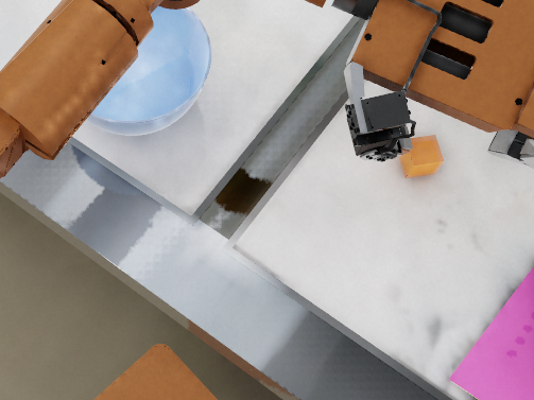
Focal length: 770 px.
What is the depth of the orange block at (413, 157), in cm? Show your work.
True size ≈ 4.0 cm
Edge pixels: (399, 160), (441, 153)
Size in pixels = sqrt((441 - 399)^2 + (160 - 153)^2) = 43 px
Depth = focal length * true size / size in pixels = 770 * 4.0 / 43 = 71.6 cm
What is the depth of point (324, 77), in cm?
78.7
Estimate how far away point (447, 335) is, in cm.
67.7
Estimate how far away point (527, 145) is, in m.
0.650
